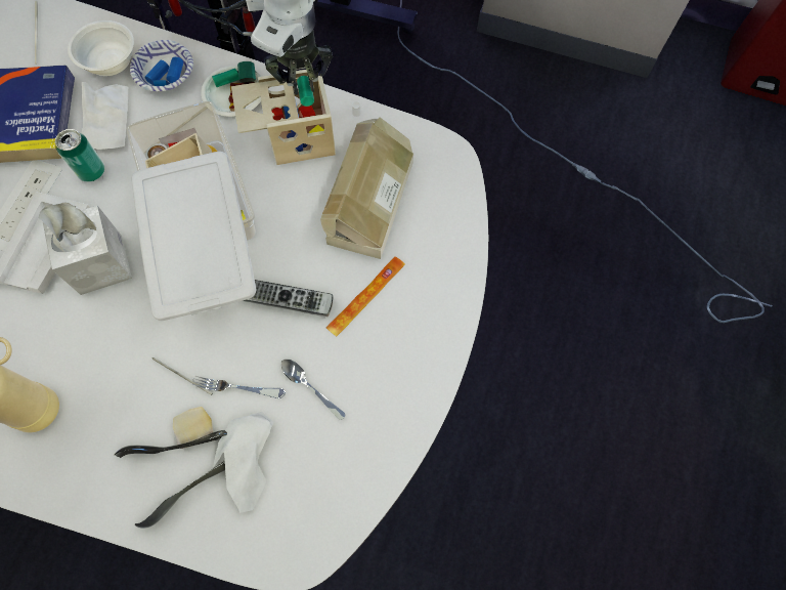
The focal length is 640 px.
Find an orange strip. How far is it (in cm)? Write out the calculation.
Position in the image: (336, 329)
Edge pixels: (330, 332), (400, 260)
Size in the image = sqrt((400 - 330)^2 + (332 - 260)^2) = 100 px
Actual size ≈ 22.0 cm
Depth = focal length * actual size / size in the image = 640 * 22.0 / 100 = 140.8 cm
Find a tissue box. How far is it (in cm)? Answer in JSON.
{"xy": [102, 256], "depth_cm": 125.7}
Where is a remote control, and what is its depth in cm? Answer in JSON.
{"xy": [261, 297], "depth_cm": 133.4}
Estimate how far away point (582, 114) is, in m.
2.481
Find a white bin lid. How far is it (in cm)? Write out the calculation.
Position in the image: (214, 263)
Edge pixels: (140, 246), (243, 225)
Size in the image = sqrt((243 - 140)^2 + (246 - 225)^2) = 105 px
Actual size ≈ 20.7 cm
Depth = focal length * actual size / size in the image = 640 * 20.7 / 105 = 126.2 cm
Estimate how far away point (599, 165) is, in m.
2.391
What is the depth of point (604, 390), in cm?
206.0
